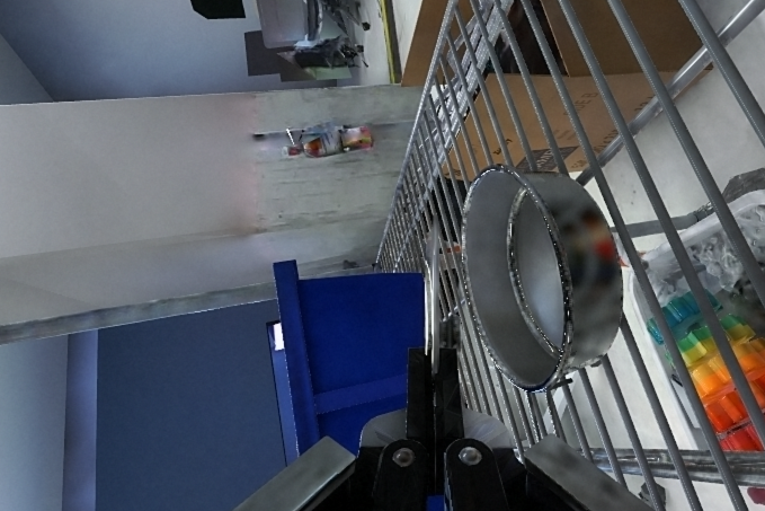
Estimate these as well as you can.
Compute the distance along the gripper's forward axis from the finger tips to the silver pan at pixel (535,258). In mm, please.
About 83 millimeters.
How far laterally do the gripper fingers have to travel to be aligned with the silver pan at pixel (535,258) in mm?
Right by 54 millimeters.
